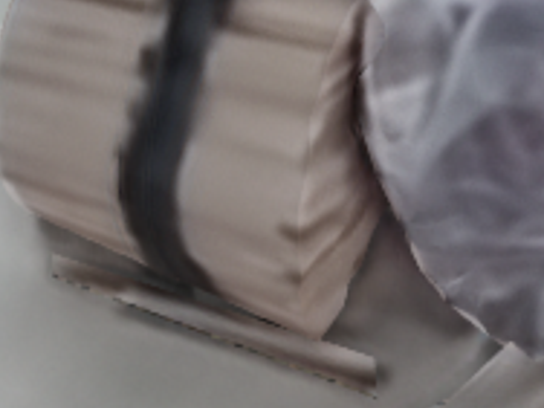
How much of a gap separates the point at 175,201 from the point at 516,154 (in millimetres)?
160

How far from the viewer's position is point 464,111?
413mm

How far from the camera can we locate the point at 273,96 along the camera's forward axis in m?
0.425

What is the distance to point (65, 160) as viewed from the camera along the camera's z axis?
18.99 inches

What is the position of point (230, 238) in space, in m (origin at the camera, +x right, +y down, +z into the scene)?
(-0.020, 0.016, 0.442)

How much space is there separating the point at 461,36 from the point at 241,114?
10.4 cm

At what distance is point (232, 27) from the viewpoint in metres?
0.435

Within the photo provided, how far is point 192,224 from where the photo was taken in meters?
0.452

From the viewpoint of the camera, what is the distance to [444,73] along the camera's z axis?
0.417m

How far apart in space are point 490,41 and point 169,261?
197 millimetres

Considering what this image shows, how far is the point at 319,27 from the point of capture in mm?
417

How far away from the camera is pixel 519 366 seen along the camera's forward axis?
43.3cm

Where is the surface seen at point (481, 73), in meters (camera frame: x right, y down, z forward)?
(0.091, -0.057, 0.412)

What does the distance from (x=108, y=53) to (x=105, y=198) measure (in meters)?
0.074
